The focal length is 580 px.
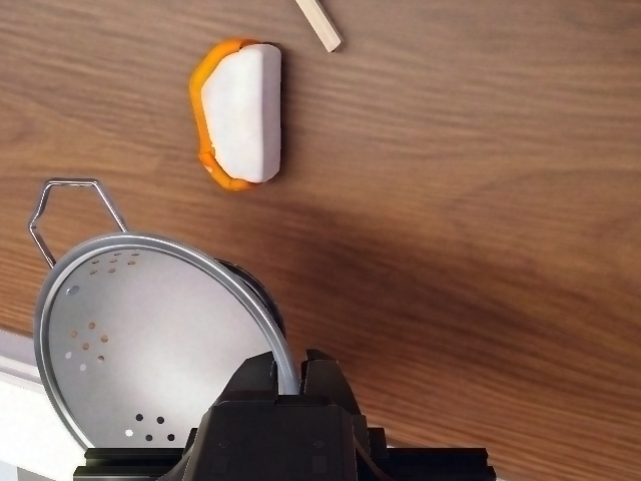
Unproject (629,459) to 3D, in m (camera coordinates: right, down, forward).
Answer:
(0.127, 0.090, 0.240)

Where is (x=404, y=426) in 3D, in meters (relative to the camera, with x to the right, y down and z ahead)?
(0.038, 0.085, 0.267)

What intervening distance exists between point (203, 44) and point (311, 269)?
0.347 ft

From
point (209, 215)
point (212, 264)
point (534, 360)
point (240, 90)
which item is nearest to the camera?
point (212, 264)

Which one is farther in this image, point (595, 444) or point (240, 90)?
point (595, 444)

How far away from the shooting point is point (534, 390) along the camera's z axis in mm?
243

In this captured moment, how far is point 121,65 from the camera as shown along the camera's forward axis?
257 millimetres

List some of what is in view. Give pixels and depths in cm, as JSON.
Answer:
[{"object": "silver colander", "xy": [160, 305], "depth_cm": 20.9}, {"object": "wooden slotted spoon", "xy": [318, 16], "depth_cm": 21.9}]

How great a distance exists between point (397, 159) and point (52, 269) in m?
0.132

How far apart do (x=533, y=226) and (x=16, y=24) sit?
9.61 inches

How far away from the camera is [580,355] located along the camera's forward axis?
0.765ft

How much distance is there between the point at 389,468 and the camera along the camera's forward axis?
0.453ft

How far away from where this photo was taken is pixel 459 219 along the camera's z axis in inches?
9.13

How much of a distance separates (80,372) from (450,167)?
0.514ft

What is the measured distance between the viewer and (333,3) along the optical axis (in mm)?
222

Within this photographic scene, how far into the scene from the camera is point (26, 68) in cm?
27.2

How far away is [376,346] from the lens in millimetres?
259

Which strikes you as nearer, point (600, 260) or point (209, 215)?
point (600, 260)
